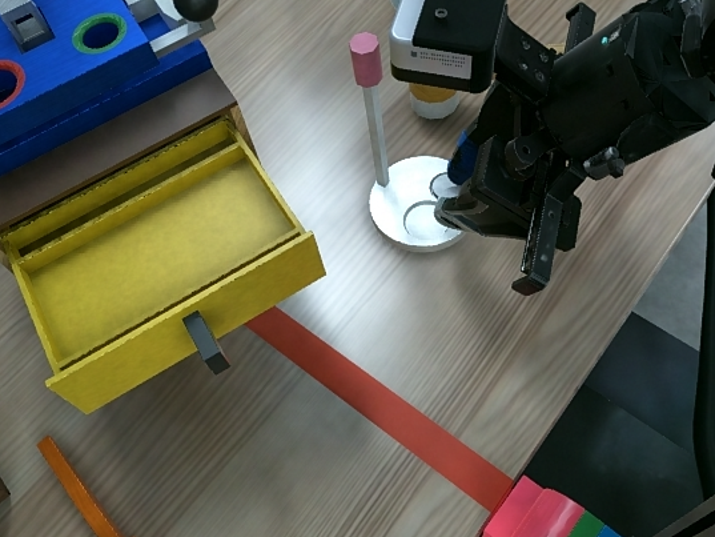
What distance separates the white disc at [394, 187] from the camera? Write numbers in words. forty-five centimetres
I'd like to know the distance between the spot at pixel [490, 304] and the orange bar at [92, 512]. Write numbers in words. twenty-four centimetres
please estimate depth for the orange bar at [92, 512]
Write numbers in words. thirty-seven centimetres
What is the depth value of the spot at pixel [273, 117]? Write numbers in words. fifty centimetres
